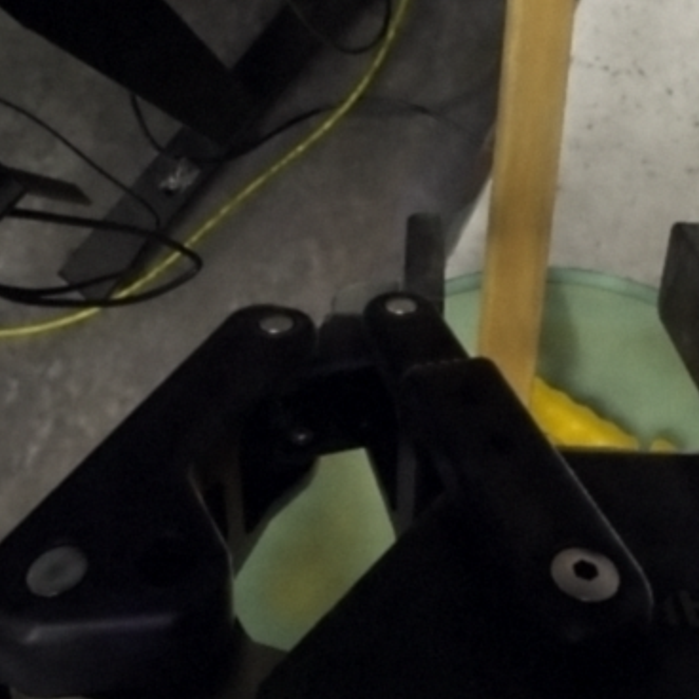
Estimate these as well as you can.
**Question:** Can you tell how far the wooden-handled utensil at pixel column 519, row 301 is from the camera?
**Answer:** Approx. 20.4 cm.

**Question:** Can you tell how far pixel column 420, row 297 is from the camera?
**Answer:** Approx. 12.8 cm.

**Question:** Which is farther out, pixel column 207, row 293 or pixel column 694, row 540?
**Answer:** Pixel column 207, row 293.

